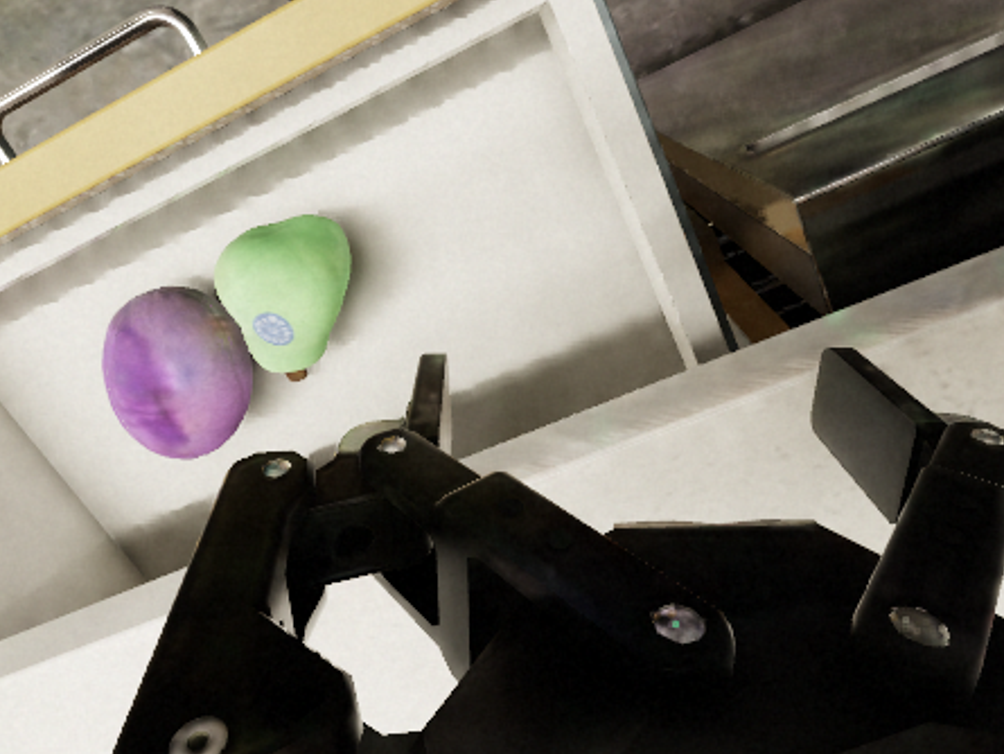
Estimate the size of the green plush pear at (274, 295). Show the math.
Real size ~ 7.5 cm
Edge pixels: (253, 356), (303, 214)
Size in pixels = sqrt((303 - 253)**2 + (356 - 214)**2) = 151 px
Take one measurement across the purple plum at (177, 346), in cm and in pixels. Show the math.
Real size ~ 8.5 cm
Edge pixels: (177, 286), (177, 457)
Size in pixels = 457 - 286 = 171 px
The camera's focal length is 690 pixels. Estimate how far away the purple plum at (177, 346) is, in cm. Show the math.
Distance = focal length * real size / size in pixels = 690 * 8.5 / 171 = 34.3 cm
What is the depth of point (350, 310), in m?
0.372
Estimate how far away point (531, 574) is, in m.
0.084
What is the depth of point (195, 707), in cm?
7.1
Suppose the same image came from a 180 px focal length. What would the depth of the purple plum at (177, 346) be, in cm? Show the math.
Distance = focal length * real size / size in pixels = 180 * 8.5 / 171 = 8.9 cm
